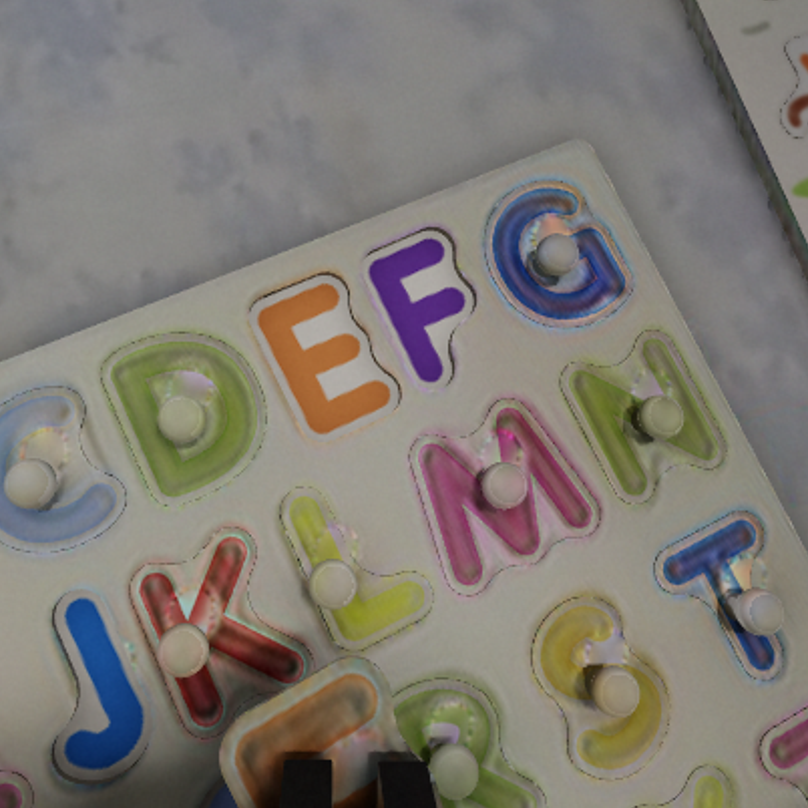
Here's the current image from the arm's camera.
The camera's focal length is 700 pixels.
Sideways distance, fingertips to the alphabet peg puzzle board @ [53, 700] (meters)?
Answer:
Left by 0.072 meters.
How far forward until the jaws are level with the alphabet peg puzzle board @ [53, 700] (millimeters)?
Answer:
60 millimeters.
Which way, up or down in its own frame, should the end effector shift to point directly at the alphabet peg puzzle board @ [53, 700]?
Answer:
Down.
